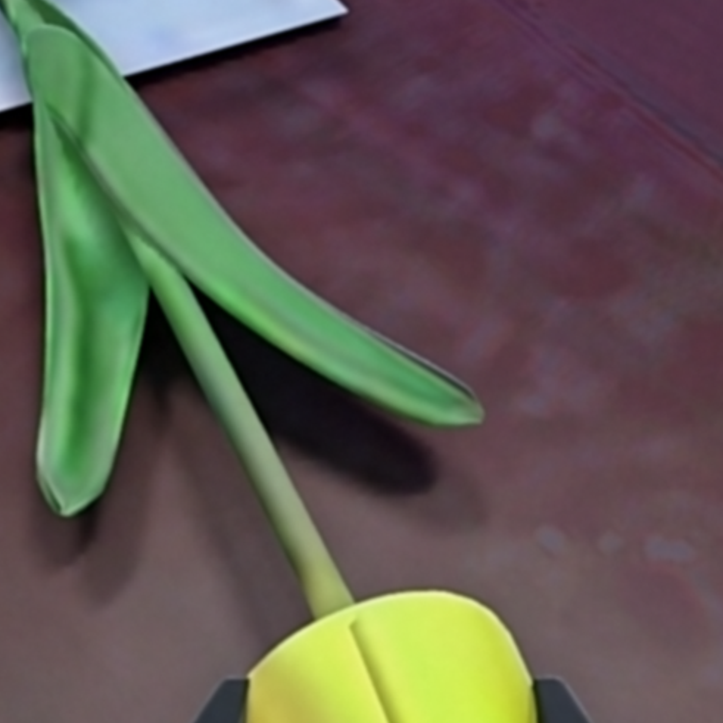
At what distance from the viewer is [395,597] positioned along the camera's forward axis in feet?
0.41

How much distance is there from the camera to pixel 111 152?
0.585 feet

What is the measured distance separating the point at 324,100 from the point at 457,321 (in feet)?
0.19

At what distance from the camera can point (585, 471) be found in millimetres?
177

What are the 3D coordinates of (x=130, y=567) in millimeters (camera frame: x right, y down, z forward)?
(-33, 29, 168)

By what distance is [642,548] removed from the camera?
170mm

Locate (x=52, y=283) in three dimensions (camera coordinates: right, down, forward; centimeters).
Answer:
(-4.5, -1.1, 17.3)

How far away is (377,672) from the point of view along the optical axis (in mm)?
116

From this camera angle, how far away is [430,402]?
15.9cm

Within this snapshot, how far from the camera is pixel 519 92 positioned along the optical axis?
22.5 cm

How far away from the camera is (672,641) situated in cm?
16.1

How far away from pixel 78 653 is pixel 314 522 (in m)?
0.04

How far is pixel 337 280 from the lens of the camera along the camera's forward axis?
198mm

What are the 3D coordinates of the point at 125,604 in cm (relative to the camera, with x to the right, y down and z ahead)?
(-3.3, 3.4, 16.5)
